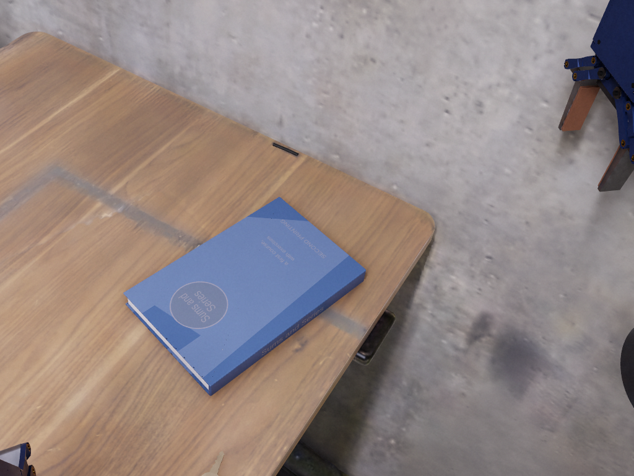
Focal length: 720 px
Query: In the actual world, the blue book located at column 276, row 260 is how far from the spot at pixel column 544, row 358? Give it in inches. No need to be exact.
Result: 18
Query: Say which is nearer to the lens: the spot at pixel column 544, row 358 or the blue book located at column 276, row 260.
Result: blue book located at column 276, row 260
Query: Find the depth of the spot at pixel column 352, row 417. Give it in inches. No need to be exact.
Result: 58
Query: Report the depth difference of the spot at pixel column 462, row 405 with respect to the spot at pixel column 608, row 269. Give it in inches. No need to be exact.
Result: 13
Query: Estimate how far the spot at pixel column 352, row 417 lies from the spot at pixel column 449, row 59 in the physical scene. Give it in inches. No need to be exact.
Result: 34
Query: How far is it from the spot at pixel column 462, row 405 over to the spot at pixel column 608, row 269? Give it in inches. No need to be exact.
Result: 17
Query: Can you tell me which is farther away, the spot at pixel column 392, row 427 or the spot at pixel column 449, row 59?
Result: spot at pixel column 392, row 427
